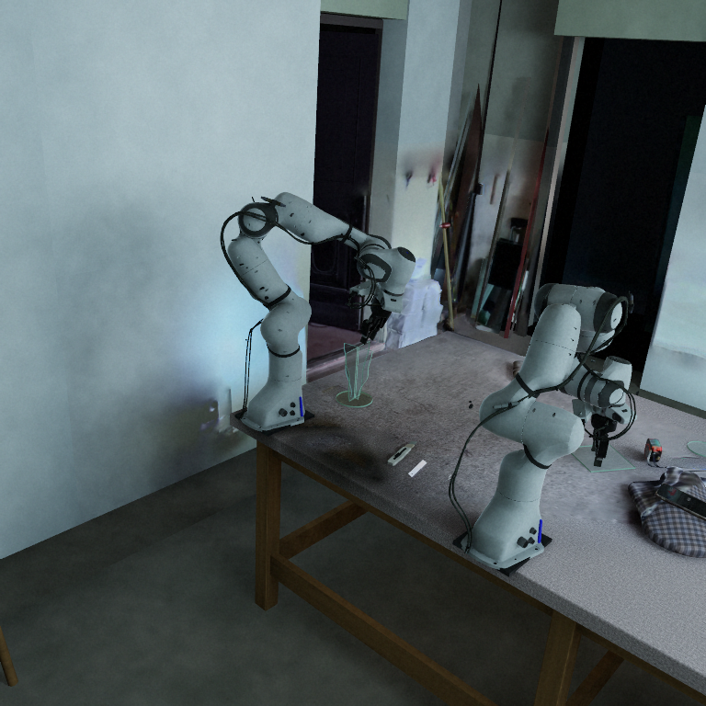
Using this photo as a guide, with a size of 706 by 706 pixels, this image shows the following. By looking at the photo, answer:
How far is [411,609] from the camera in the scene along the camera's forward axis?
9.178 ft

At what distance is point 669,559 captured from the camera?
6.165 ft

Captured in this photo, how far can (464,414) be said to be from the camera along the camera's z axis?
2.56m

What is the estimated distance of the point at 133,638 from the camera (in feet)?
8.46

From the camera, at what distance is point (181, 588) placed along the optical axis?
2824 millimetres

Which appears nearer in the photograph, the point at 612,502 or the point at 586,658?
the point at 612,502

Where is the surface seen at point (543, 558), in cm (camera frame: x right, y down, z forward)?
(48.0, 51.7, 185.2)

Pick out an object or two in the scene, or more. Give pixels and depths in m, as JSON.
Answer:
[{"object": "black smartphone", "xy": [686, 500], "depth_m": 2.012}, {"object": "clear green glass structure", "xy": [352, 396], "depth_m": 2.596}]

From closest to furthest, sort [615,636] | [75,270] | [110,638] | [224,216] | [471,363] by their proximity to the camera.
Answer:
[615,636] < [110,638] < [75,270] < [471,363] < [224,216]

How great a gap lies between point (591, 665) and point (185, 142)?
8.196 feet

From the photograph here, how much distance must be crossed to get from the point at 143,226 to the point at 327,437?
1.23 metres

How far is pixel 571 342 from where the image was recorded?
175.8 centimetres

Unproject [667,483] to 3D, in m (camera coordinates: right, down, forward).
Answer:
(0.908, 0.378, 2.121)

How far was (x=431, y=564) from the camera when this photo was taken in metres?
3.04

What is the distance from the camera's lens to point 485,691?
2.46 meters

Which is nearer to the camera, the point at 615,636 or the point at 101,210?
the point at 615,636

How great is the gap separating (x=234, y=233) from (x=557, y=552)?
2.05 m

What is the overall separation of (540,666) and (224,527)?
1.40 m
